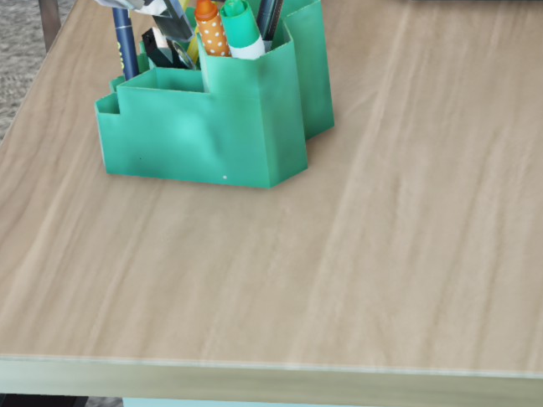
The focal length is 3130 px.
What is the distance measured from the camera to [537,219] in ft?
5.82

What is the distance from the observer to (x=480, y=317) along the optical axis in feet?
5.55

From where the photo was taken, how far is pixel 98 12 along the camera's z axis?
6.722ft

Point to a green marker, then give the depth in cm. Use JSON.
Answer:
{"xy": [259, 49], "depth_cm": 179.1}

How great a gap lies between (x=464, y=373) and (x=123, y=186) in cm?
29.3

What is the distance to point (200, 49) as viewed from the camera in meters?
1.82

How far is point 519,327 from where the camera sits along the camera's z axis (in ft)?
5.52

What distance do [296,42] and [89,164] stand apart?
5.81 inches

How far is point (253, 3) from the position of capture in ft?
6.17

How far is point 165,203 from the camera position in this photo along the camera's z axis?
1.83m

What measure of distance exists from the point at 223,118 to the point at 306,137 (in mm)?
77

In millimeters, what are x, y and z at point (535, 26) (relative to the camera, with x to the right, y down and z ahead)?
(167, -112, 1973)

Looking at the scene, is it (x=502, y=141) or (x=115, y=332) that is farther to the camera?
(x=502, y=141)

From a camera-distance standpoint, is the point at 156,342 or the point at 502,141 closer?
the point at 156,342

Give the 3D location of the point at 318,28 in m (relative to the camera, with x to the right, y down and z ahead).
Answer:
(0.028, -0.103, 1.851)

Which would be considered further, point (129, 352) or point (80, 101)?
point (80, 101)

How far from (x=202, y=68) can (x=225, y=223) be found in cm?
9.4

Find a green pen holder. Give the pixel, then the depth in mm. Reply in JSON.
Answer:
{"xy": [204, 111], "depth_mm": 1818}

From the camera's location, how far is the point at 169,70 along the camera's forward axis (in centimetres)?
184.2
